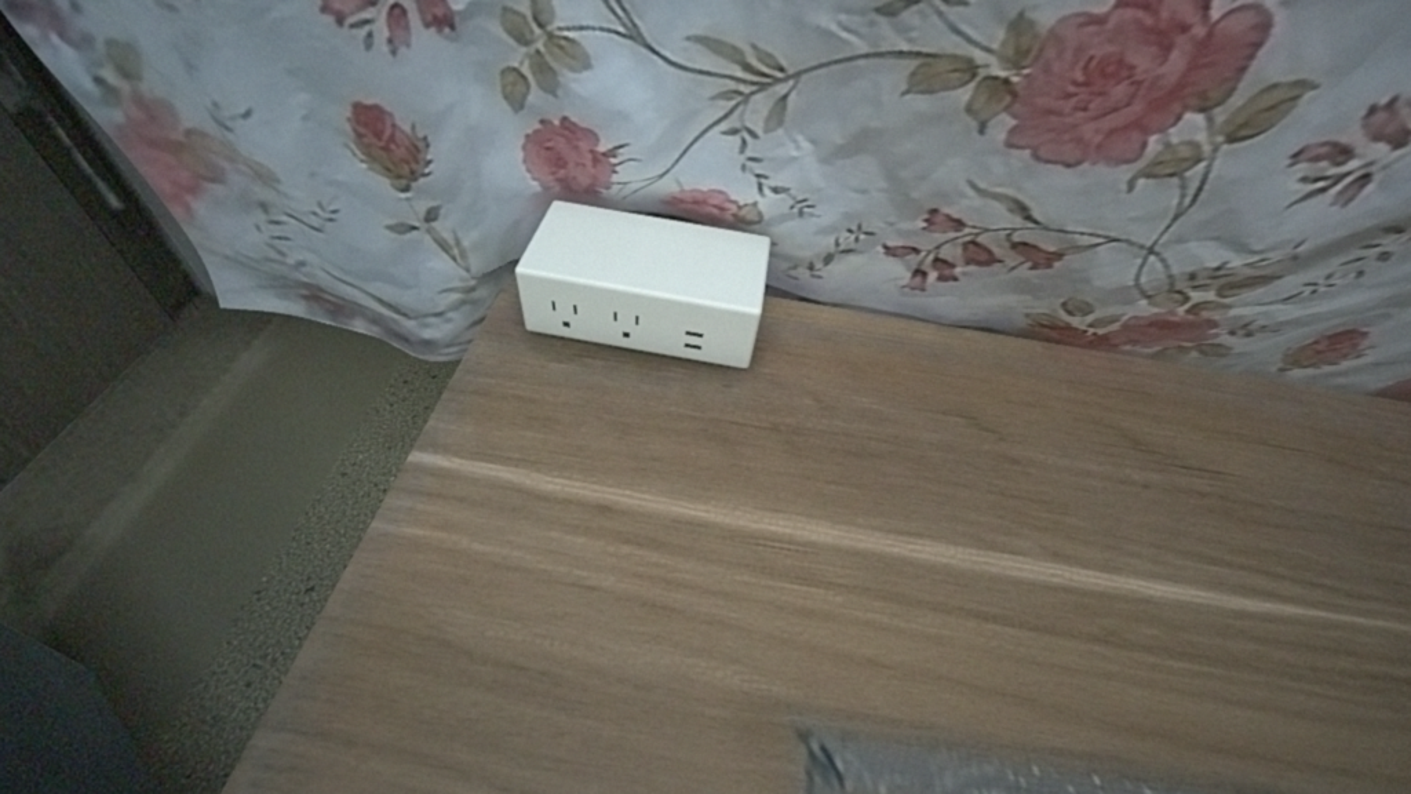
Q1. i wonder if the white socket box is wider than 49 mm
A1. Yep

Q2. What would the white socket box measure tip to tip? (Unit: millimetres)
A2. 136 mm

